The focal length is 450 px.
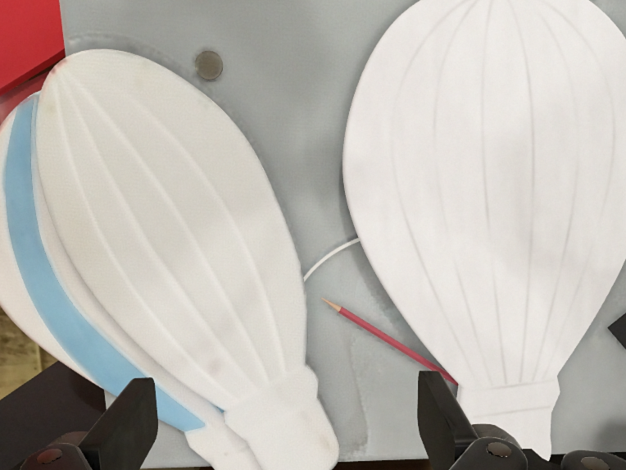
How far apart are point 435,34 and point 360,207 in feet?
0.45

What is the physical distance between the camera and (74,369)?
37.5 cm

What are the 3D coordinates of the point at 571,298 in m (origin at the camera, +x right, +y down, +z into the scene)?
(0.211, 0.052, 0.365)

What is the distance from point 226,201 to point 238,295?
0.08 meters

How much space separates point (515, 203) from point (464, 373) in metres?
0.14

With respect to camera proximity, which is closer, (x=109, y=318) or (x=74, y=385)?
(x=109, y=318)

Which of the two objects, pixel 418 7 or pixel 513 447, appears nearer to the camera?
pixel 513 447

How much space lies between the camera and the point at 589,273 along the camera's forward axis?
1.192 feet

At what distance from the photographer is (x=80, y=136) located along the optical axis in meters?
0.34

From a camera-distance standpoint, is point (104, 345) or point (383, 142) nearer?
point (383, 142)

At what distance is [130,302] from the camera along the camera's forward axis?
35.9 cm

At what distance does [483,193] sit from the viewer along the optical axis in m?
0.35

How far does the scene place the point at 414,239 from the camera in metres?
0.35

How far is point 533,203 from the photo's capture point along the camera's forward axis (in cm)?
35.2

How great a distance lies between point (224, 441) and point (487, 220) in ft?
0.94

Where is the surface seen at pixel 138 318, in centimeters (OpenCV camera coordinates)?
(-14.2, 6.8, 36.1)

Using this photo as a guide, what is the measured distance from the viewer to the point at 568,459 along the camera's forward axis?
96 millimetres
